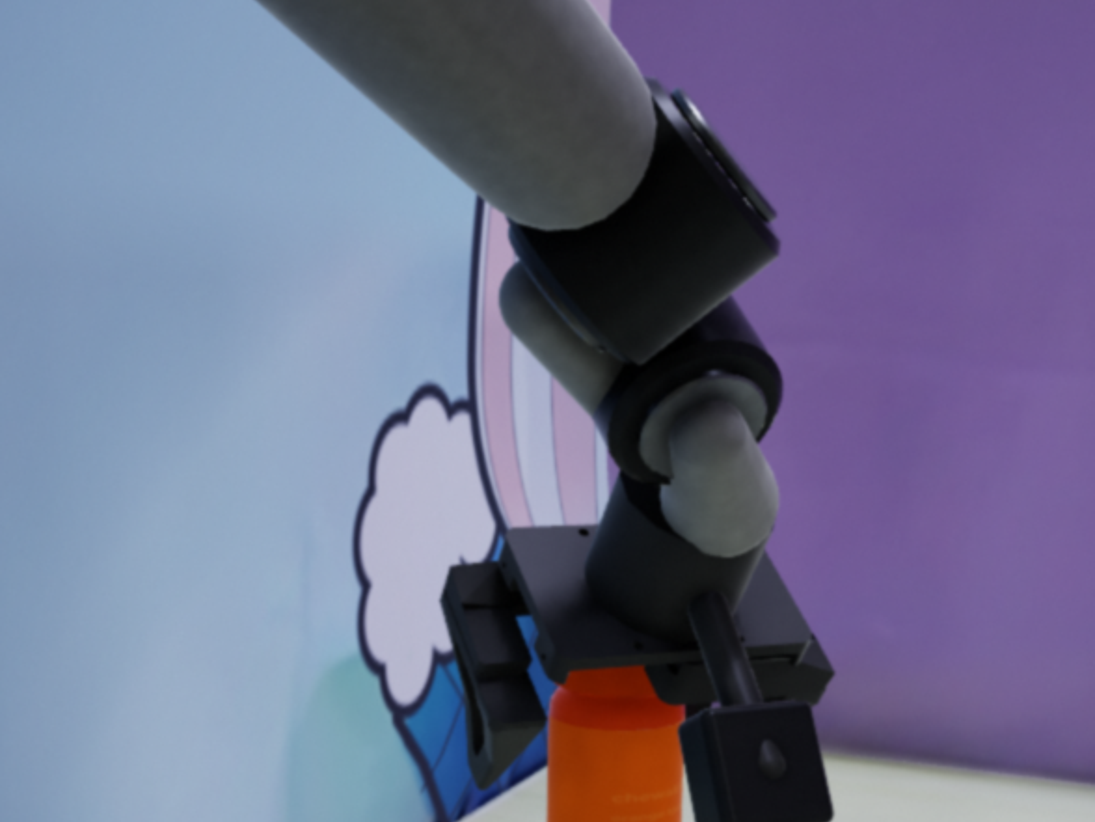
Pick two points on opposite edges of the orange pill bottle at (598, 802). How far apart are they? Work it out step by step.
Real size ≈ 5.2 cm
Edge pixels: (547, 801), (681, 804)
Size in pixels = √((681 − 547)² + (804 − 801)²) = 134 px
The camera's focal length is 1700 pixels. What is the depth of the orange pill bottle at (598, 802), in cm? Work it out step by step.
Depth = focal length × real size ÷ size in pixels = 1700 × 5.2 ÷ 134 = 66.0 cm
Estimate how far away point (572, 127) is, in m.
0.424
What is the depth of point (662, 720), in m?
0.645
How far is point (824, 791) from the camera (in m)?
0.551
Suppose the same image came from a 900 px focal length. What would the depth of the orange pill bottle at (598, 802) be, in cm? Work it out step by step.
Depth = focal length × real size ÷ size in pixels = 900 × 5.2 ÷ 134 = 34.9 cm
